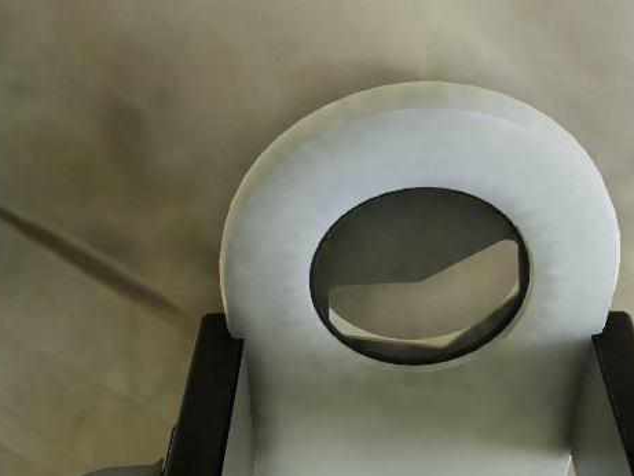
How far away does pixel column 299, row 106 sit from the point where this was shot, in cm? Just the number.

15

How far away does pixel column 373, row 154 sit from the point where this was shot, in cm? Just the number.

12

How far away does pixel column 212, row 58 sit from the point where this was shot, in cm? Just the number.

14

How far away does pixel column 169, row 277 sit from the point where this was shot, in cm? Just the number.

16

